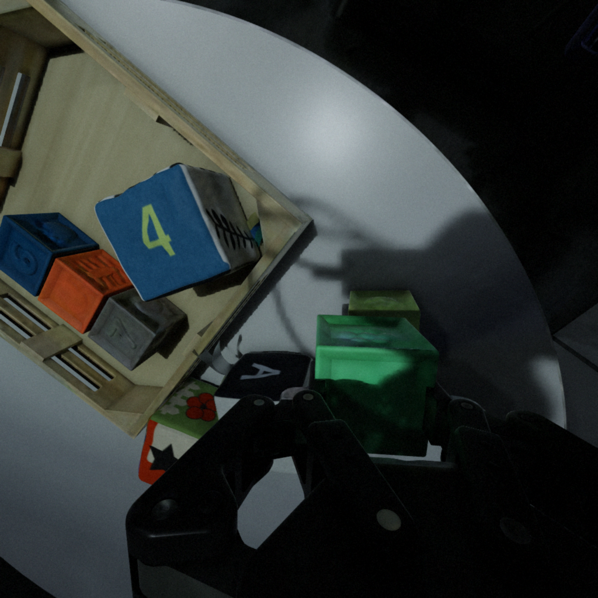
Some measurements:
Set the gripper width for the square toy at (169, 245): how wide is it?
105 mm

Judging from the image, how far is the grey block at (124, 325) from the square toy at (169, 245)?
118 mm

